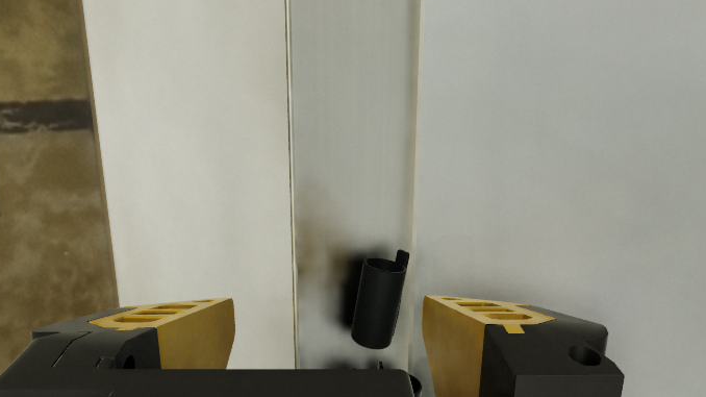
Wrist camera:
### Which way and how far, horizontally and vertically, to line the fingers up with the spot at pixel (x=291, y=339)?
3.0 cm left, 9.5 cm down

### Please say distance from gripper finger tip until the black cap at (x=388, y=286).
~2.4 cm

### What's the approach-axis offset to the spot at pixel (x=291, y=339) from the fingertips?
~13.9 cm

